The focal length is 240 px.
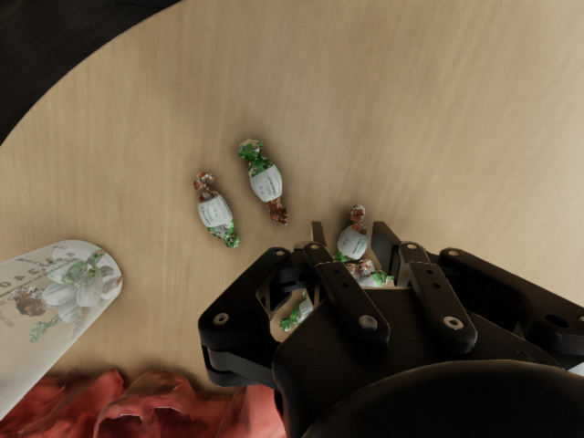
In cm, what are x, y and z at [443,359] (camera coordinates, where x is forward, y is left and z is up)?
(6.8, -4.3, -4.0)

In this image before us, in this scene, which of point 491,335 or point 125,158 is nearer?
point 491,335

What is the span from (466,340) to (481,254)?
0.16 meters

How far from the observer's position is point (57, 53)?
778mm

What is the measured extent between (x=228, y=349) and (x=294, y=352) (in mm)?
23

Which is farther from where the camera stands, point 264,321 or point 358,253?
point 358,253

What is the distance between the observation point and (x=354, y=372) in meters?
0.06

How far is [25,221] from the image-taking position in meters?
0.19

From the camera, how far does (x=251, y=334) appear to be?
0.249 ft

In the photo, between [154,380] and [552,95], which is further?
[154,380]

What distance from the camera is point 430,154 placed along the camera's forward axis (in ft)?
0.53

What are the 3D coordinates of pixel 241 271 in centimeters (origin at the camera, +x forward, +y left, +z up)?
(20.1, 4.3, -4.5)

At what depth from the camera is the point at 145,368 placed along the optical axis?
24.8cm

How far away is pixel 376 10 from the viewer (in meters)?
0.14

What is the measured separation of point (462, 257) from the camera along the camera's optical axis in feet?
0.38

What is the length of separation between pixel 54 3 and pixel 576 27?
3.970 ft

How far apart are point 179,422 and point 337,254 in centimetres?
21.1

